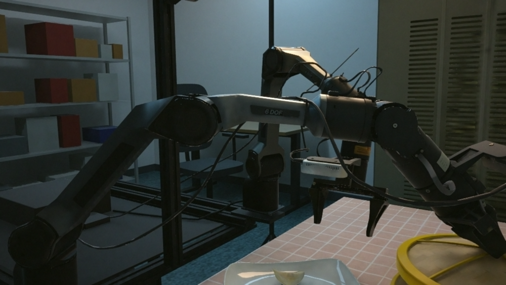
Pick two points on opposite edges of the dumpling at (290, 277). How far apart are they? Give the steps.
Physical size ≈ 5.0 cm
Opposite edges: (275, 276), (302, 278)
Apparent size = √((302 - 275)² + (278 - 276)²) = 27 px
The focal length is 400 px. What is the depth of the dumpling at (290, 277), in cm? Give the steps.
Distance = focal length · physical size / apparent size = 400 · 5.0 / 27 = 74.1 cm
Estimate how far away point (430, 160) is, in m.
0.509
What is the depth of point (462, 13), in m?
1.274
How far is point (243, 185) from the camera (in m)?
1.095
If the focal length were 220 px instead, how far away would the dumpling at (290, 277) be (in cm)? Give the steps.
Distance = focal length · physical size / apparent size = 220 · 5.0 / 27 = 40.7 cm
